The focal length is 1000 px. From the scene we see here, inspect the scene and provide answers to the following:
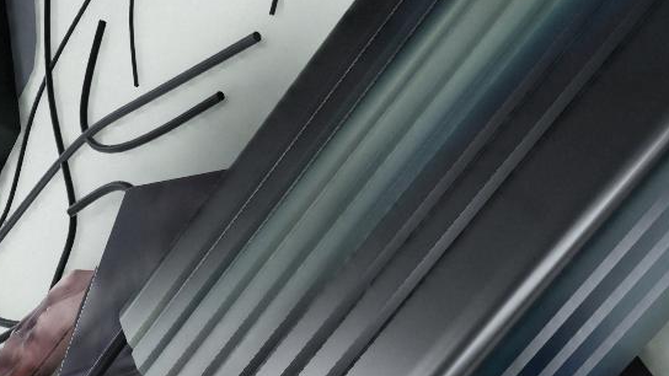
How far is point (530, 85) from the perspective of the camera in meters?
0.219

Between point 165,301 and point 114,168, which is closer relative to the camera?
point 165,301

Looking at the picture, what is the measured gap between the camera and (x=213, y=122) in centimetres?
43.0

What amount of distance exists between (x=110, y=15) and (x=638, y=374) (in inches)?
14.94

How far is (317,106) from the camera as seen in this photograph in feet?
0.879

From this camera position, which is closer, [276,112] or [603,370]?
[603,370]

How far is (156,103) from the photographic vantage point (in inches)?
18.60

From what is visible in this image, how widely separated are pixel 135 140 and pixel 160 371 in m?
0.216

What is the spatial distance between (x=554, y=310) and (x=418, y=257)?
0.106 feet

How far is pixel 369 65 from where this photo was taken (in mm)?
258

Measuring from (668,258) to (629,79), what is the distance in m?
0.040

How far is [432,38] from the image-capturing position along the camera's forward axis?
0.246 metres

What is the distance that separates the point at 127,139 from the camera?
485 millimetres

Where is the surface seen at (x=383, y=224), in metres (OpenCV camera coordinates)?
(0.011, 0.008, 0.233)

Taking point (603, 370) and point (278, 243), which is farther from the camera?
point (278, 243)

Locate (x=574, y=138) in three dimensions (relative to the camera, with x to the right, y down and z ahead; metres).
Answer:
(0.049, -0.010, 0.204)

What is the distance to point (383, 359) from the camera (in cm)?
21.7

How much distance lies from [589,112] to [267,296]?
0.094 m

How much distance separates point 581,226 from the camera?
19.8 cm

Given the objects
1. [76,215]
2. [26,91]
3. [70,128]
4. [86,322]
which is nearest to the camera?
[86,322]

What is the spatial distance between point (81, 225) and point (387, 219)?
0.298 m

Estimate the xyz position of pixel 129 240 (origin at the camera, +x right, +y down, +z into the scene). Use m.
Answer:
(-0.081, 0.021, 0.393)

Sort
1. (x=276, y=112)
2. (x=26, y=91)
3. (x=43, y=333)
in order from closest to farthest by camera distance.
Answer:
(x=276, y=112) → (x=43, y=333) → (x=26, y=91)
